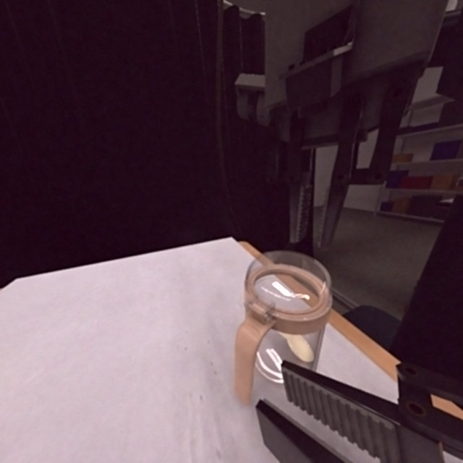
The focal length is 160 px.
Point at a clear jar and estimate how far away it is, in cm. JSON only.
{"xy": [281, 306], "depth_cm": 12.1}
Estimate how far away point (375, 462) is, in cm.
11.4
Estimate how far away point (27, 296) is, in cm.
29.2
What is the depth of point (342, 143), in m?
0.109
